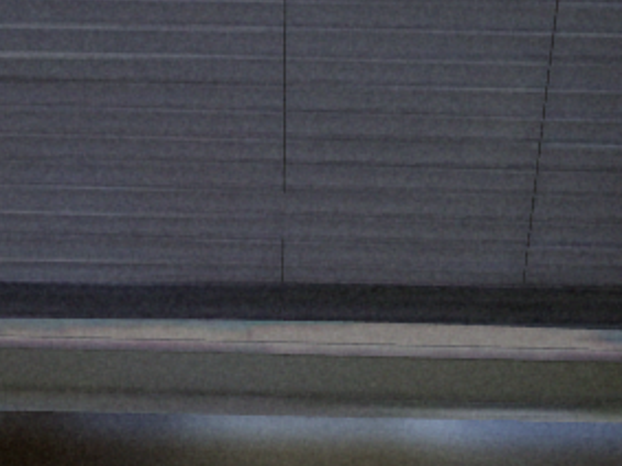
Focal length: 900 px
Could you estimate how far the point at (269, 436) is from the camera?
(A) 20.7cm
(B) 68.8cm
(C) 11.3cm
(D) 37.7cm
B
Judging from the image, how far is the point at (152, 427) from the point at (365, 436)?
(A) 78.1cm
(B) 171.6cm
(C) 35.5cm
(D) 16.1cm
D
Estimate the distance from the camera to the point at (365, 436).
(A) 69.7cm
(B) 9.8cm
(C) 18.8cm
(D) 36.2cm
A
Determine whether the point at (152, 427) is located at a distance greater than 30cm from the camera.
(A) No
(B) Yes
B
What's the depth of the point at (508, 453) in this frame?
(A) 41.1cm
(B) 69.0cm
B
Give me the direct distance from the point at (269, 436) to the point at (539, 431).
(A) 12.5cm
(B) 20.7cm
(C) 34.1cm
B
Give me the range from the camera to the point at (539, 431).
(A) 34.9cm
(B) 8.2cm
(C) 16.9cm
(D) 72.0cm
D
